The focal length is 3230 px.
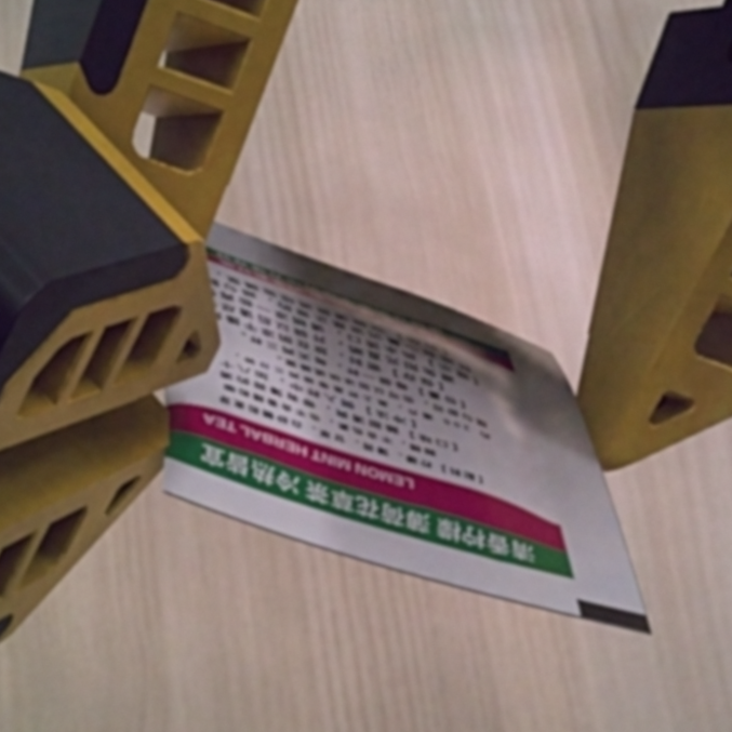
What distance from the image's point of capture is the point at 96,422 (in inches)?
16.60

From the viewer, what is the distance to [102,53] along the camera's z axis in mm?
431

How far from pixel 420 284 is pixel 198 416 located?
28.4cm

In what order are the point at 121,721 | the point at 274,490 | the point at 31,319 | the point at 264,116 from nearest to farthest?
the point at 31,319 < the point at 274,490 < the point at 121,721 < the point at 264,116

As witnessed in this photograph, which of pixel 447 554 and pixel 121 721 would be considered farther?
pixel 121 721

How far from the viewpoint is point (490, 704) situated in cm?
62.9

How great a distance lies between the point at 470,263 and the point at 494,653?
0.366 feet

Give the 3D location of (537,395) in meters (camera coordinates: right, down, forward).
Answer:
(0.026, 0.004, 0.483)

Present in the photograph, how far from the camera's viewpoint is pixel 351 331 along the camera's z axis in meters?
0.470

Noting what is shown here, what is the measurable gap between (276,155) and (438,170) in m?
0.038

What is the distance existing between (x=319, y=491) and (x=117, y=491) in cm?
2.8

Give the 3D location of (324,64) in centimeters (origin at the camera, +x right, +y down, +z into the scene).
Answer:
(-1.0, -7.1, 76.6)

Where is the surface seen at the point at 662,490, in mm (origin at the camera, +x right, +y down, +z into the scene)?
(61, 26, 667)

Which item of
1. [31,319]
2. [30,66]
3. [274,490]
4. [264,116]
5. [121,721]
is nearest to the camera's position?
[31,319]

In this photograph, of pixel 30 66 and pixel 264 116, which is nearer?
pixel 30 66

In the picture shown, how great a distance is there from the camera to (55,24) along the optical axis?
0.450 m

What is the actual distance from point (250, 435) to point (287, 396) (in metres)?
0.014

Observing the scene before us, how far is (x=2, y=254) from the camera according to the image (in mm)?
361

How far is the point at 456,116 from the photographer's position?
0.751 m

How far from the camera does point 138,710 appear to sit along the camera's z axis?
2.072ft

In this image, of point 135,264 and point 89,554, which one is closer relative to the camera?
point 135,264

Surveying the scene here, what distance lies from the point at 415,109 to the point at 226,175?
12.43 inches

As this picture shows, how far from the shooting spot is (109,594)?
65.3 centimetres
